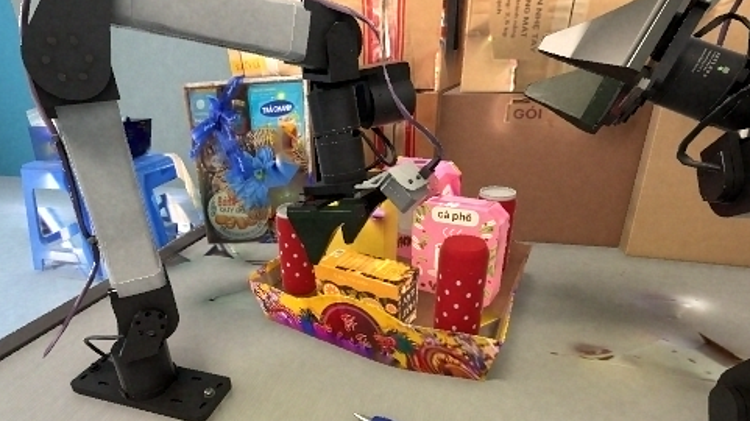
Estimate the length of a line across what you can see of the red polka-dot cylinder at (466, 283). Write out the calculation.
Real span ≈ 5.6 cm
Endpoints: (436, 280), (484, 286)
Span in pixels = √((484 - 436)² + (286 - 280)²) = 48 px
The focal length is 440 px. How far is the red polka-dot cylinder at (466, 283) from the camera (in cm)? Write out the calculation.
Distance from the camera = focal length · real span / span in pixels = 440 · 5.6 / 48 = 51.3 cm
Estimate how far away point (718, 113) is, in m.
0.35
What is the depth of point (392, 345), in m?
0.56
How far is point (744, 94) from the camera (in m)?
0.34
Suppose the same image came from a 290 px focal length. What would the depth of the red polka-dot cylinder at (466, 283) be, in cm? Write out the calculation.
Distance from the camera = focal length · real span / span in pixels = 290 · 5.6 / 48 = 33.8 cm
